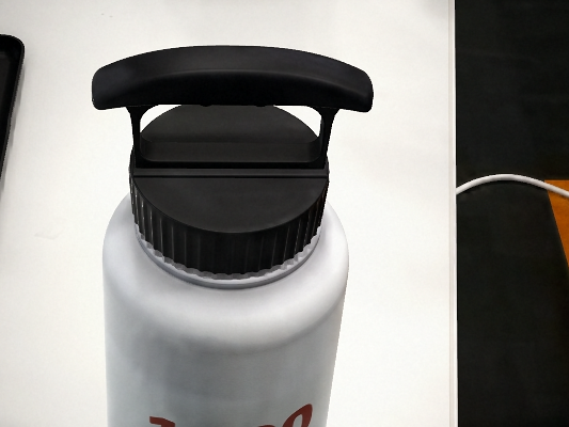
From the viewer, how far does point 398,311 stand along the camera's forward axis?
797mm

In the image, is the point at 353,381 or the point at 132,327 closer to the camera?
the point at 132,327

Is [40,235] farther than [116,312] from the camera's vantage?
Yes

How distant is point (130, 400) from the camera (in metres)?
0.565

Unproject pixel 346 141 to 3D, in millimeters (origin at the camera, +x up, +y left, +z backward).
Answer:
(43, -37, -889)

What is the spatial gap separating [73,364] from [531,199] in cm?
124.5

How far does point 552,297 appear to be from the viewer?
180.5 cm

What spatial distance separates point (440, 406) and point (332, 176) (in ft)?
0.562

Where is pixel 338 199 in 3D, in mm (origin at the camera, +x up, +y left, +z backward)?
(8, -31, -854)

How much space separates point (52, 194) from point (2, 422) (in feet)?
0.520

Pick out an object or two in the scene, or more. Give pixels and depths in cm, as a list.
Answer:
- black bottle lid (217, 212): 50.3 cm

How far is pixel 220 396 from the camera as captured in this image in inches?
21.26

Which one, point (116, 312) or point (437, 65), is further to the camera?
point (437, 65)

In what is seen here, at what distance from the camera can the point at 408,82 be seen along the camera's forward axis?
3.055ft

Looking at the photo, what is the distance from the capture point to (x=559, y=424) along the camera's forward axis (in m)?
1.667

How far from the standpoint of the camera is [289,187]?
1.684 feet

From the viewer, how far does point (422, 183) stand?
86.8 cm

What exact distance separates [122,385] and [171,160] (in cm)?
10.1
